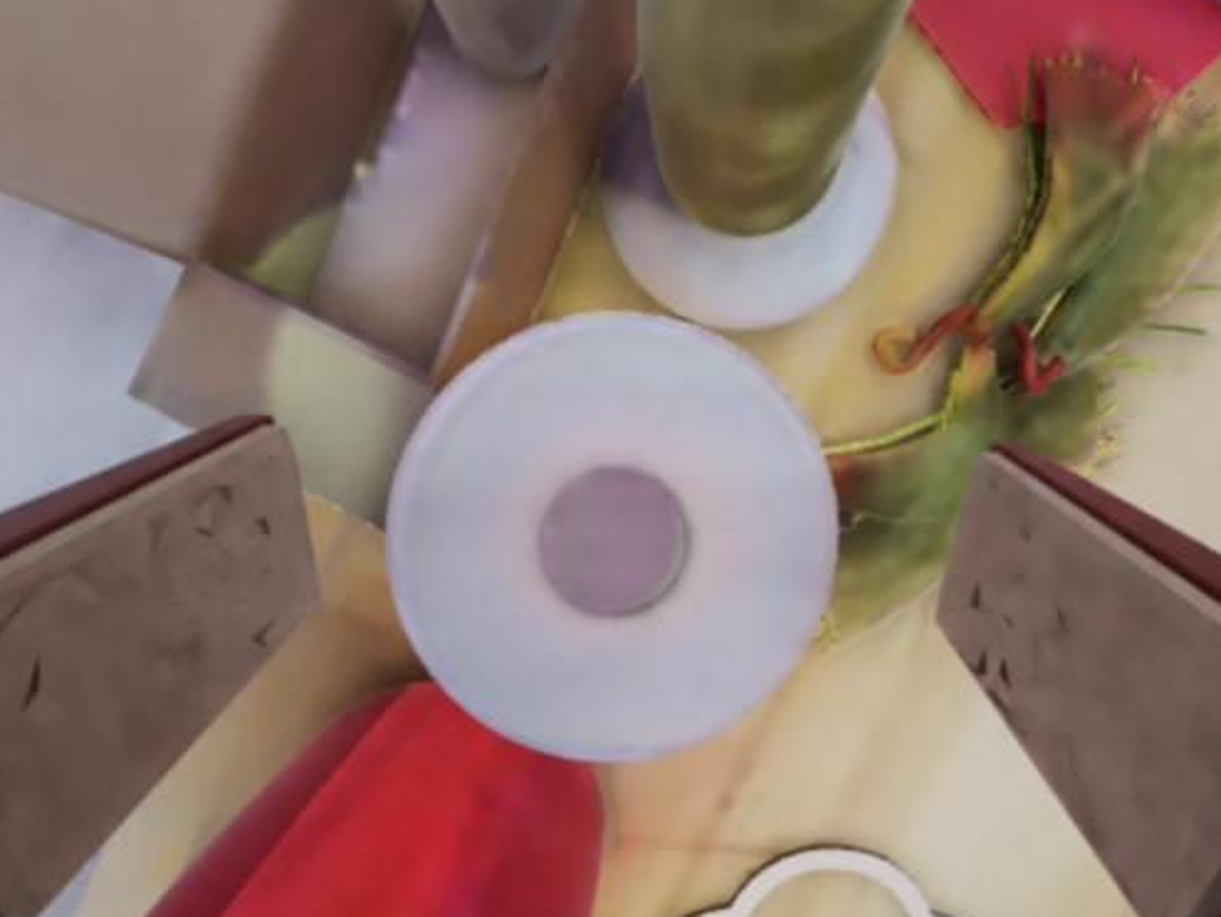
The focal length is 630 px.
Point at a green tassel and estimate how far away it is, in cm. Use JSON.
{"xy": [1118, 236], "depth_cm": 13.9}
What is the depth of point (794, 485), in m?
0.08
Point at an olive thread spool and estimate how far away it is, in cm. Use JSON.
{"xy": [745, 169], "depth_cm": 9.9}
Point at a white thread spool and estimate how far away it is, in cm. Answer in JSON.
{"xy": [522, 557], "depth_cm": 8.3}
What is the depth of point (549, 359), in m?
0.08
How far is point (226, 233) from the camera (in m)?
0.11
